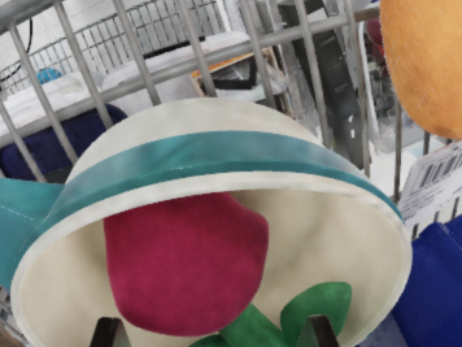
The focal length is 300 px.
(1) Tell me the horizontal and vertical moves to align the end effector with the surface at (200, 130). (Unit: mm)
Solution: 4 mm left, 66 mm up
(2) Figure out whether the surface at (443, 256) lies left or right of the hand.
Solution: Right
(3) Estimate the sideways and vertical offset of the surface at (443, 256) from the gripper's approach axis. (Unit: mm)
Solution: 130 mm right, 16 mm down
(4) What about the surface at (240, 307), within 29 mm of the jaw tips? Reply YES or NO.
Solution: YES
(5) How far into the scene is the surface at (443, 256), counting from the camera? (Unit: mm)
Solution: 124 mm
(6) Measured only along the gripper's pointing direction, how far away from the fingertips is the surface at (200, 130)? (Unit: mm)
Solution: 8 mm
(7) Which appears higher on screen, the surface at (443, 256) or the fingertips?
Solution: The surface at (443, 256)
